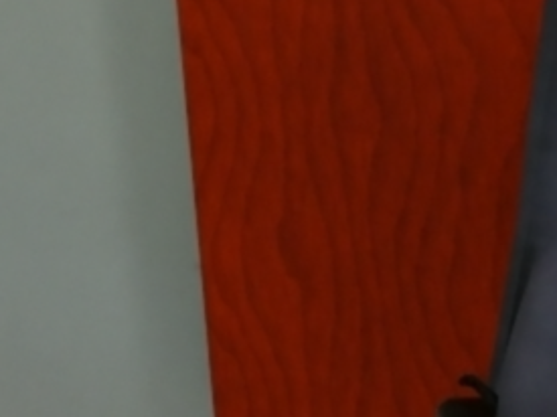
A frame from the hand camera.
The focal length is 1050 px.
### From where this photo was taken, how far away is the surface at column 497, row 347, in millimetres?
Estimated at 125 mm.

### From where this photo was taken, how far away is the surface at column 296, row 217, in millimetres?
Estimated at 204 mm.

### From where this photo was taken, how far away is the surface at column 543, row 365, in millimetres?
Estimated at 107 mm.

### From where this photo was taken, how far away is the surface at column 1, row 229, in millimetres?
Estimated at 342 mm.

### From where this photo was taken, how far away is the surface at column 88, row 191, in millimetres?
Estimated at 322 mm.

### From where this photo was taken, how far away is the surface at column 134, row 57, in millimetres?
Estimated at 299 mm.

